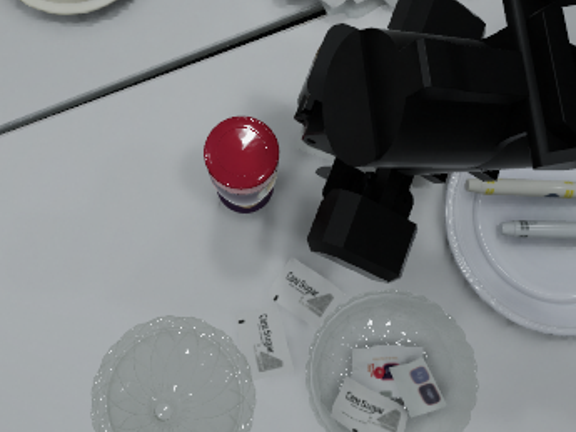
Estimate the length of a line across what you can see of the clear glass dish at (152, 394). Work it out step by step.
Physical size: about 12.8 cm
Edge pixels: (92, 396), (255, 407)
Apparent size = sqrt((255 - 92)^2 + (407 - 396)^2) = 163 px
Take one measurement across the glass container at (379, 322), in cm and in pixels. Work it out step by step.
Physical size: about 12.3 cm
Edge pixels: (305, 378), (477, 378)
Apparent size = 477 - 305 = 172 px
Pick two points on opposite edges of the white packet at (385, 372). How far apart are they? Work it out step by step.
Physical size: about 3.9 cm
Edge pixels: (384, 396), (387, 345)
Apparent size = sqrt((387 - 384)^2 + (396 - 345)^2) = 51 px
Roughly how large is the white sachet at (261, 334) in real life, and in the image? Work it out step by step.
Physical size: about 5.4 cm
Edge pixels: (255, 310), (272, 376)
Apparent size = sqrt((272 - 255)^2 + (376 - 310)^2) = 68 px
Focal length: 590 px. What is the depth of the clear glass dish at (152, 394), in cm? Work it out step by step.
Distance = focal length * physical size / apparent size = 590 * 12.8 / 163 = 46.3 cm
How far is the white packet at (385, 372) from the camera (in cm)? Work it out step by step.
Distance = focal length * physical size / apparent size = 590 * 3.9 / 51 = 45.1 cm
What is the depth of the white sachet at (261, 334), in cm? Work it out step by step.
Distance = focal length * physical size / apparent size = 590 * 5.4 / 68 = 46.9 cm
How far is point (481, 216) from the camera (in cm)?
49.6
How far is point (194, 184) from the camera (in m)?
0.502
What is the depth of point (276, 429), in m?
0.467
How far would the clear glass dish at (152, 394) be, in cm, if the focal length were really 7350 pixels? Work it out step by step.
Distance = focal length * physical size / apparent size = 7350 * 12.8 / 163 = 577.2 cm
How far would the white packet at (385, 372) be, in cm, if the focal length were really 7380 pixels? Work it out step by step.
Distance = focal length * physical size / apparent size = 7380 * 3.9 / 51 = 564.4 cm
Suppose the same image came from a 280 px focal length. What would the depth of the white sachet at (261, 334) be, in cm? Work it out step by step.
Distance = focal length * physical size / apparent size = 280 * 5.4 / 68 = 22.2 cm
